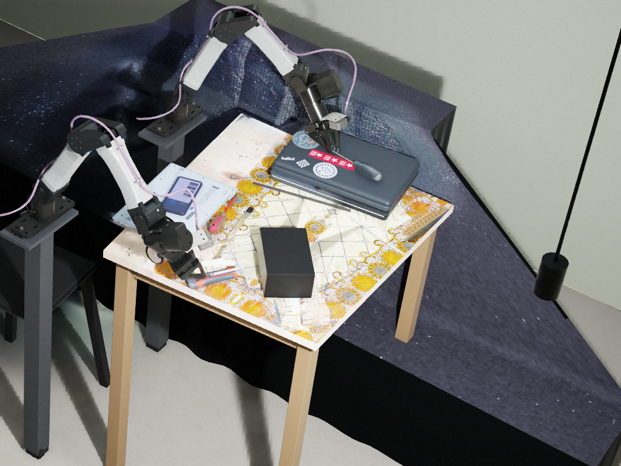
[INFO] the black laptop at (285,179) z-depth: 14 ft.
[INFO] the utility knife at (231,273) distance to camera: 13 ft.
[INFO] lens-to-spot at (7,326) distance: 16 ft.
[INFO] the black box at (288,272) depth: 13 ft.
